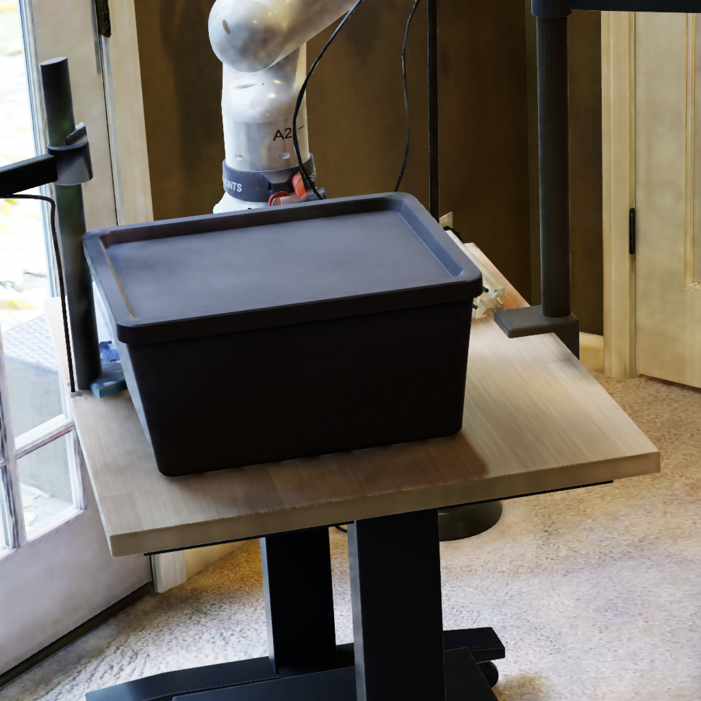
### Which one is farther, camera-wise: the floor lamp at (433, 108) or the storage box lid at (252, 248)?
(1) the storage box lid
(2) the floor lamp
(2)

### Which one is farther, camera-wise: the spot at pixel (341, 7) or the spot at pixel (201, 186)?
(1) the spot at pixel (341, 7)
(2) the spot at pixel (201, 186)
(2)

### Which one is farther, camera-wise: the spot at pixel (296, 176) or the spot at pixel (636, 463)?
(1) the spot at pixel (296, 176)
(2) the spot at pixel (636, 463)
(1)

### Which one is farther, camera-wise: the spot at pixel (42, 176) or the spot at pixel (42, 608)?
(1) the spot at pixel (42, 176)
(2) the spot at pixel (42, 608)
(2)

